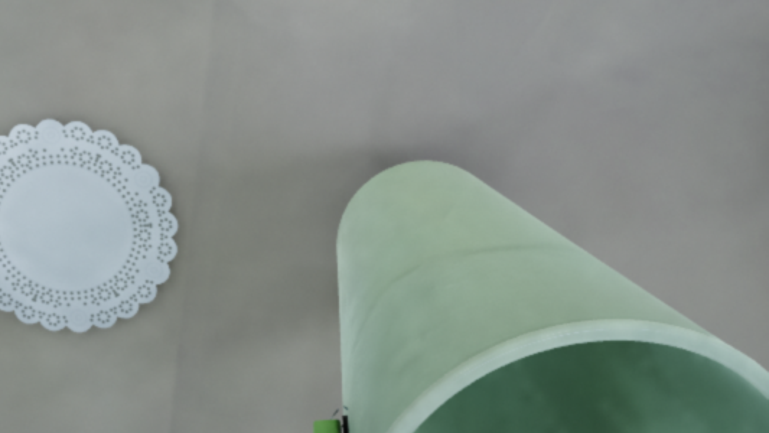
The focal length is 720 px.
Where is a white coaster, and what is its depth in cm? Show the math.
Position in the image: (108, 231)
Opposite edges: (64, 127), (64, 327)
Size in pixels = 327 - 127 = 200 px
Real size ≈ 9.3 cm
Depth = focal length × real size / size in pixels = 720 × 9.3 / 200 = 33.5 cm
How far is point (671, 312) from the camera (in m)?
0.133
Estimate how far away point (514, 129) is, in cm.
31.4
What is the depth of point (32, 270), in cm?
32.2
